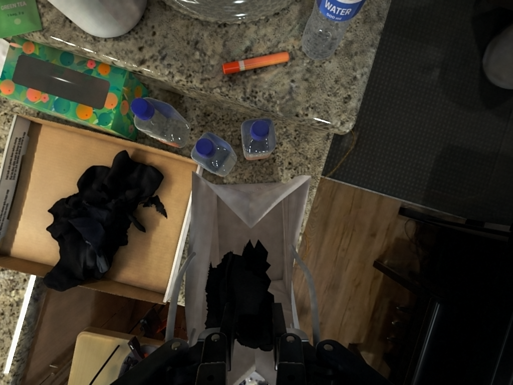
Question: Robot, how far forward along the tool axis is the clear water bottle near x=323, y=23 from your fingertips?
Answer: Approx. 17.3 cm.

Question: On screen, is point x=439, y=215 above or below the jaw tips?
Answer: Above.

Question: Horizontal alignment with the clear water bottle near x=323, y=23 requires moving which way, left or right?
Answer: Right.

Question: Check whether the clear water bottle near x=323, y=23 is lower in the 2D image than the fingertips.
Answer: No.

